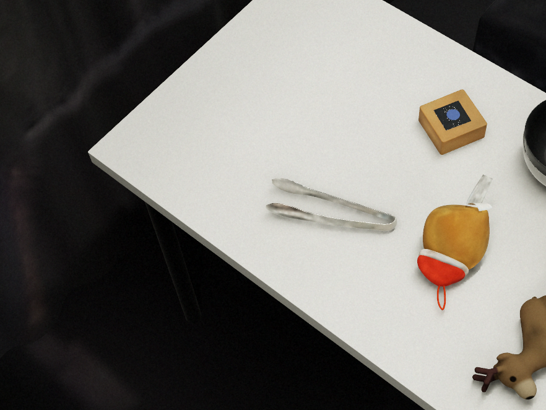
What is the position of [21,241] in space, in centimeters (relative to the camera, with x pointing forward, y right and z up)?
(216.2, -55.5, -8.1)

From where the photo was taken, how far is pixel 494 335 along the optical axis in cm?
155.0

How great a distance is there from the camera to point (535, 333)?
4.892ft

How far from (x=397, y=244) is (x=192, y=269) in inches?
37.16

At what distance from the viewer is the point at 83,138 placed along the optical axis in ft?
6.821

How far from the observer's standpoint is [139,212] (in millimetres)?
2506

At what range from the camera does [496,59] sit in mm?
1867

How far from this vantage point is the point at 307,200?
1701 millimetres

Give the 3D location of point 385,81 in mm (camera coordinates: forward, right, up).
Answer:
(1821, 208, 229)

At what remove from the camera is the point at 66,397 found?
2.334 metres

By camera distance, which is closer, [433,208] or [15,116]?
[433,208]

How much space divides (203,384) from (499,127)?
986 mm

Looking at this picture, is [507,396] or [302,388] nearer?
[507,396]

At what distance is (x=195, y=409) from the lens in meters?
2.297

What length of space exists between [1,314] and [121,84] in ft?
2.002

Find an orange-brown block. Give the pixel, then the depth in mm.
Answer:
(454, 129), 1705 mm

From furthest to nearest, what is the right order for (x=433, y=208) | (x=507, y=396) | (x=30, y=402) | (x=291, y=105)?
1. (x=30, y=402)
2. (x=291, y=105)
3. (x=433, y=208)
4. (x=507, y=396)

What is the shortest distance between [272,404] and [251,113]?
0.800 metres
